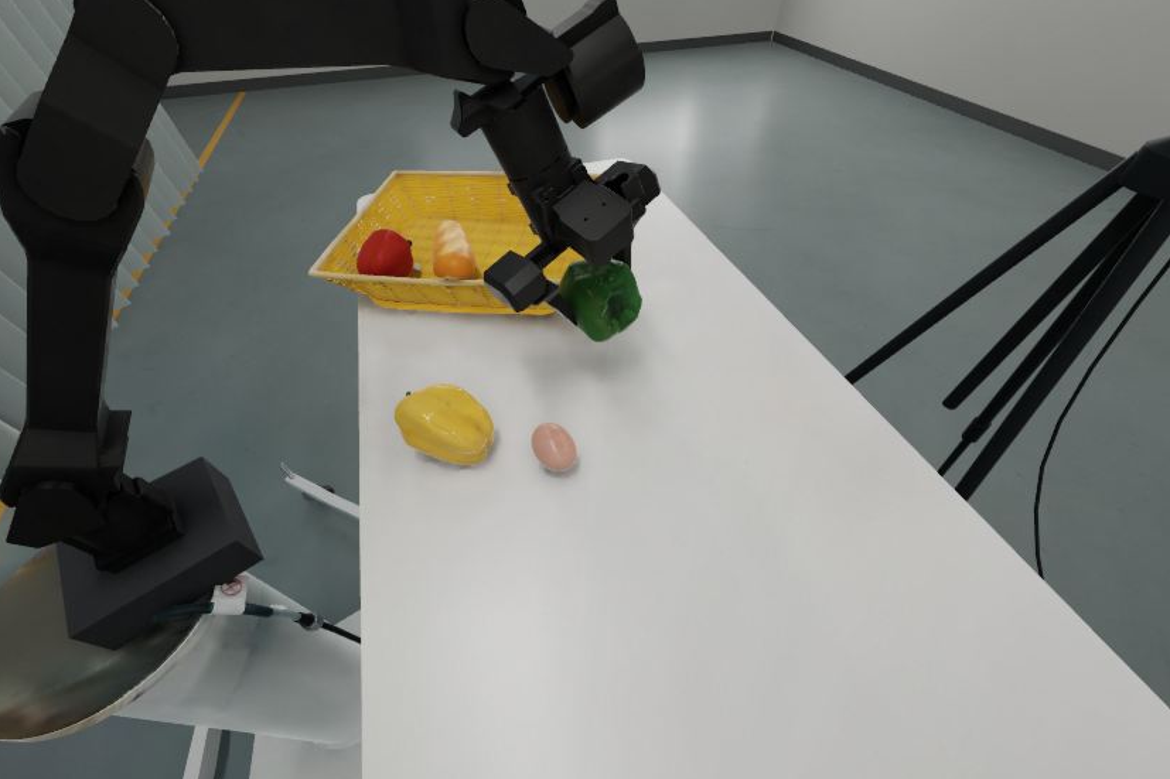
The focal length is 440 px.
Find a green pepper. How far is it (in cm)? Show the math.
Pixel: (604, 313)
Endpoints: (571, 309), (636, 280)
Span in the image = √((636 − 571)² + (309 − 280)²) = 71 px
True span ≈ 7.3 cm
Distance from the camera = focal length × true span / span in the image = 440 × 7.3 / 71 = 45.2 cm
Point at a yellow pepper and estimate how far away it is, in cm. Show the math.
Pixel: (460, 430)
Endpoints: (399, 401), (492, 441)
Span in the image = √((492 − 399)² + (441 − 401)²) = 101 px
True span ≈ 10.4 cm
Distance from the camera = focal length × true span / span in the image = 440 × 10.4 / 101 = 45.3 cm
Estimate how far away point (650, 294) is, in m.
0.690
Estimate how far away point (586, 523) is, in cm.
44.7
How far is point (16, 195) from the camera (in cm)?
23.5
